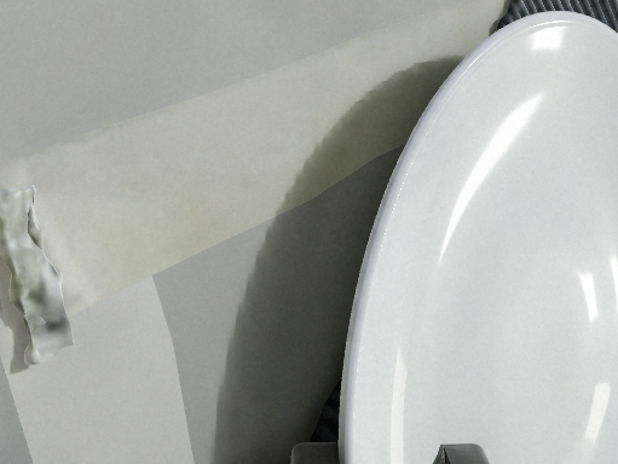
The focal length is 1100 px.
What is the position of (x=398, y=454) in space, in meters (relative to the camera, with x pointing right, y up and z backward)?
(0.015, -0.038, -0.184)

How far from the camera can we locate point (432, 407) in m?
0.19

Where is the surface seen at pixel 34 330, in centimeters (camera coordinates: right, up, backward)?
(-3.4, -1.2, -13.7)

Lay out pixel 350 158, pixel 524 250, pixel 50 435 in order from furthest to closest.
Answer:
pixel 524 250, pixel 350 158, pixel 50 435

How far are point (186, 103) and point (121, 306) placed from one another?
30mm

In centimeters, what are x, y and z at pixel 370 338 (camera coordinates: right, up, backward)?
(1.0, -1.7, -17.0)

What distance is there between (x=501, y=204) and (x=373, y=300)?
48 millimetres

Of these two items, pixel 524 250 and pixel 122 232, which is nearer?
pixel 122 232

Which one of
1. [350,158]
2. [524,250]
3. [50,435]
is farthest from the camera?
[524,250]

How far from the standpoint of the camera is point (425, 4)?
20.0 centimetres

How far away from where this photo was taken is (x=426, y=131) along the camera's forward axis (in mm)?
175

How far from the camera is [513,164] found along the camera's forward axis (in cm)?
20.8

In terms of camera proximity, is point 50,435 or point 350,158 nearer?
point 50,435

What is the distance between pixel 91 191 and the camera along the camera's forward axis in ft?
0.47

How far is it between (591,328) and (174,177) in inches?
4.64

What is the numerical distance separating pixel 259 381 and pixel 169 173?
38 millimetres

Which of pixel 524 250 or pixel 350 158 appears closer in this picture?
pixel 350 158

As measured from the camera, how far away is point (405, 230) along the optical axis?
0.18m

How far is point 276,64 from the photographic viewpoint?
0.17 m

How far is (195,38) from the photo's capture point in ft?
0.51

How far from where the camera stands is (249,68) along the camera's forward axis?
16.6 centimetres

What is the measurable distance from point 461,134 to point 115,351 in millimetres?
73

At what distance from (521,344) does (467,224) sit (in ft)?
0.10
